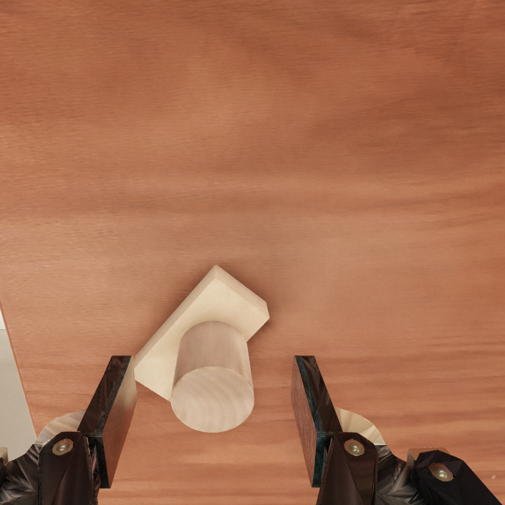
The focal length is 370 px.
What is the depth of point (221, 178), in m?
0.145
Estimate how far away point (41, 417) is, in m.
0.186
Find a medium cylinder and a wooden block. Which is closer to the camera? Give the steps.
Medium cylinder: at (221, 389), depth ≈ 12.5 cm
Wooden block: at (222, 293), depth ≈ 14.6 cm
Depths: 12.5 < 14.6
Answer: medium cylinder
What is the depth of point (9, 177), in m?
0.145
